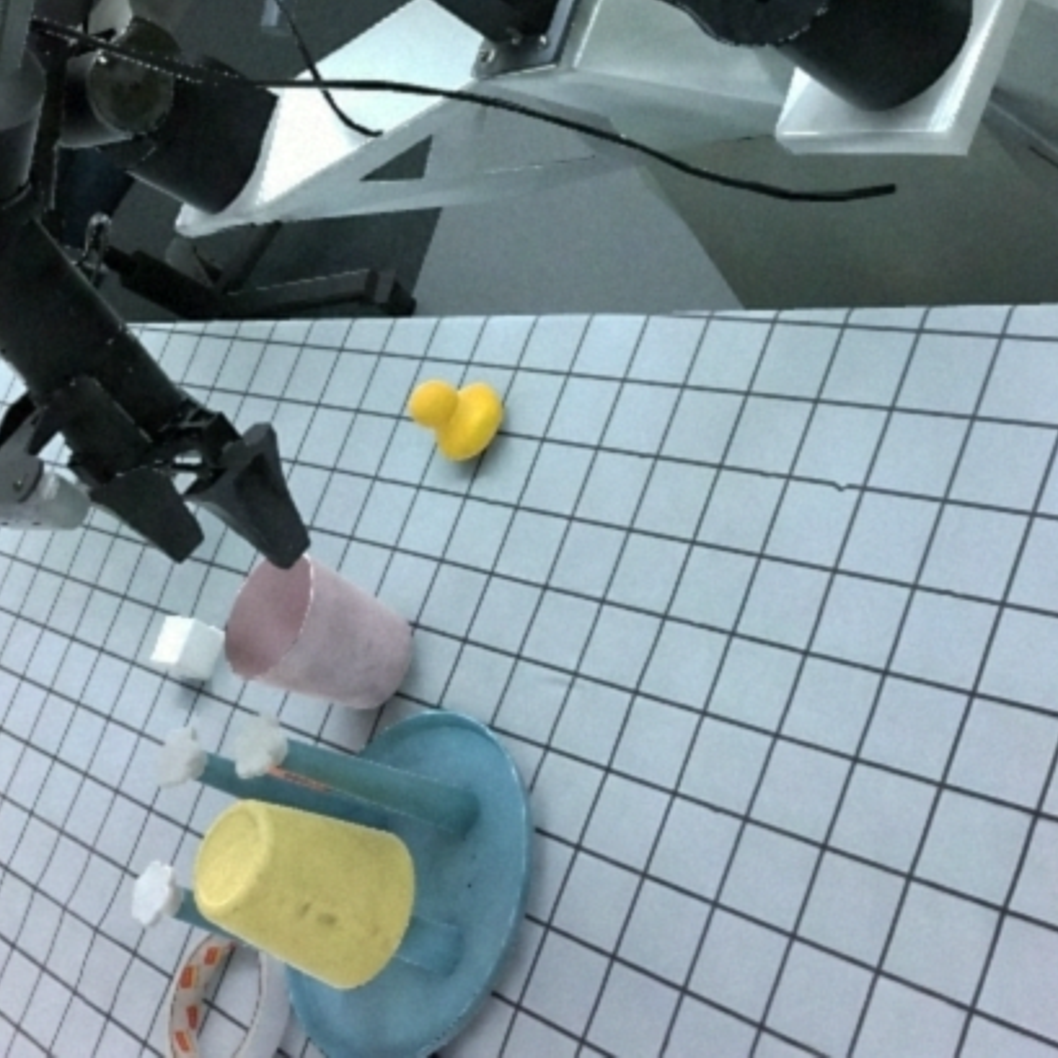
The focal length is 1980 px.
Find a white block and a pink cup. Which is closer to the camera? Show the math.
White block: at (187, 655), depth ≈ 123.0 cm
Pink cup: at (303, 642), depth ≈ 104.0 cm
Comparison: 104.0 < 123.0
Answer: pink cup
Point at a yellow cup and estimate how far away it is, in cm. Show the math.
Pixel: (303, 901)
Opposite edges: (194, 868), (408, 921)
Size in the image = √((408 - 194)² + (921 - 868)²) = 220 px
Physical size ≈ 10.2 cm
Distance = focal length × physical size / size in the image = 1980 × 10.2 / 220 = 91.8 cm
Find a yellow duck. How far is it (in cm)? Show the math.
Pixel: (479, 412)
Opposite edges: (428, 383), (488, 443)
Size in the image = √((488 - 428)² + (443 - 383)²) = 85 px
Physical size ≈ 4.9 cm
Distance = focal length × physical size / size in the image = 1980 × 4.9 / 85 = 114.1 cm
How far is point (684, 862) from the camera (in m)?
0.887
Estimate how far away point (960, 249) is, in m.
1.311
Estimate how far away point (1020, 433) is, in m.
0.846
